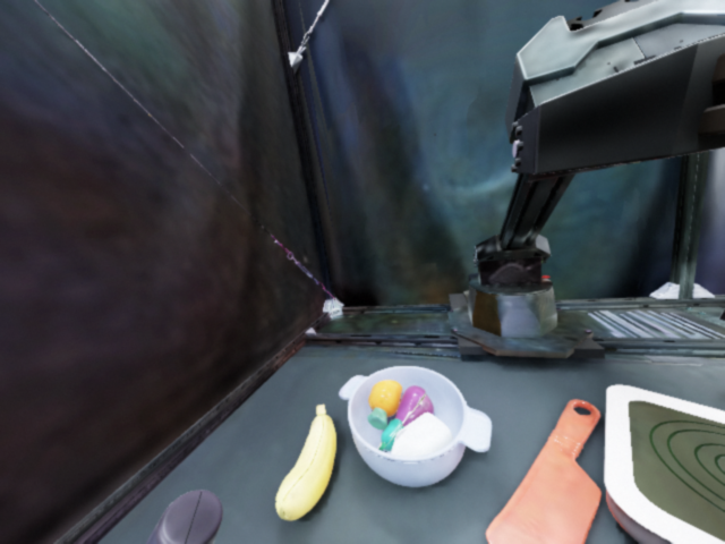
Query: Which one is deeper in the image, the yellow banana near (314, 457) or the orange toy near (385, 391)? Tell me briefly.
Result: The orange toy.
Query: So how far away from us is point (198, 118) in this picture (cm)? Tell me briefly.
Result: Estimated at 34.7 centimeters.
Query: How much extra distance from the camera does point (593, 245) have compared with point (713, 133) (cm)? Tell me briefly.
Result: Something like 42.1 centimeters.
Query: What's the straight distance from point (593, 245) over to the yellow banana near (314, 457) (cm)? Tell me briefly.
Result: About 65.4 centimeters.
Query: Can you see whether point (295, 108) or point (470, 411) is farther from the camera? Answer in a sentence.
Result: That's point (295, 108).
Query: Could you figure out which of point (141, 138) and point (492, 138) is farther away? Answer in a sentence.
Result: That would be point (492, 138).
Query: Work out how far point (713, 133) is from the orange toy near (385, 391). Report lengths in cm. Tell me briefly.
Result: ~27.2 centimeters
